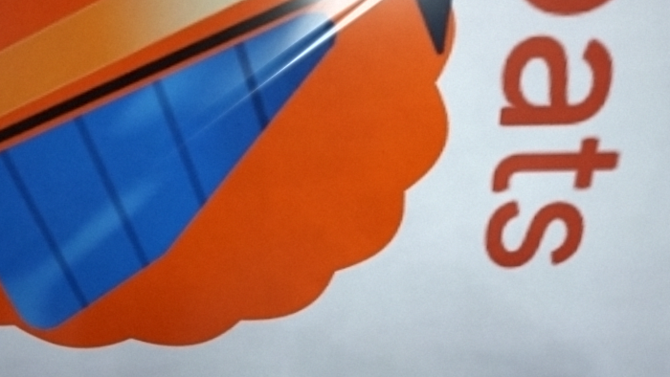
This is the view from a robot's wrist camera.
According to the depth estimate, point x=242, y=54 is 3.0in from the camera.
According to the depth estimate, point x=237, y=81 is 3.0in from the camera.
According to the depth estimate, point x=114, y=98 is 3.1in from the camera.
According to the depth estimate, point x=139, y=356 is 3.8in from the camera.
